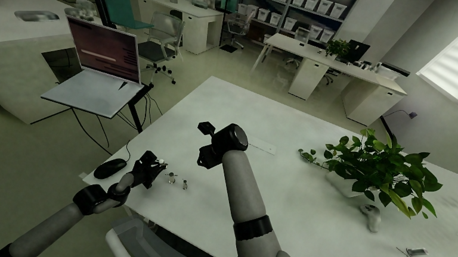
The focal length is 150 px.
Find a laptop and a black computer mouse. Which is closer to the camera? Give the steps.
Laptop: pixel (94, 90), depth ≈ 74.2 cm
Black computer mouse: pixel (119, 163), depth ≈ 66.1 cm
Comparison: 66.1 < 74.2
Closer: black computer mouse
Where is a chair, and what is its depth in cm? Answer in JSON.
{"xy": [163, 42], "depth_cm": 192.0}
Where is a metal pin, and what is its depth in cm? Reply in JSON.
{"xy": [424, 251], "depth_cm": 63.4}
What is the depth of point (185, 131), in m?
0.90
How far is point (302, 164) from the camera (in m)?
0.91
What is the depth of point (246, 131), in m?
1.01
